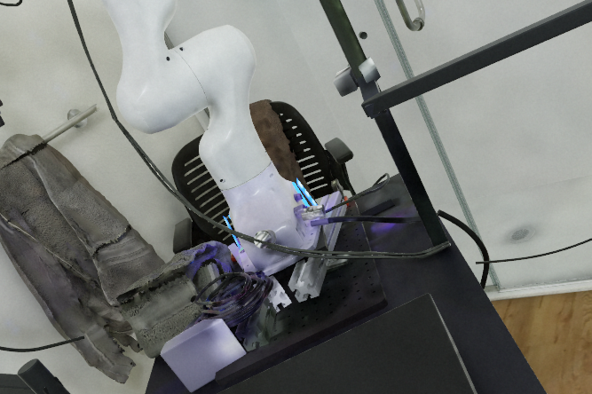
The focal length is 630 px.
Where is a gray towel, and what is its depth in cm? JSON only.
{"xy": [41, 203], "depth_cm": 151.8}
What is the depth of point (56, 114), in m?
1.674
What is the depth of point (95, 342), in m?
1.602
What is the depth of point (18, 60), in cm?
160.5
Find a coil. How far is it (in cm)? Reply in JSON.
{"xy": [235, 279], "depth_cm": 108.9}
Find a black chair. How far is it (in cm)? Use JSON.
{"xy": [335, 152], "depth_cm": 183.1}
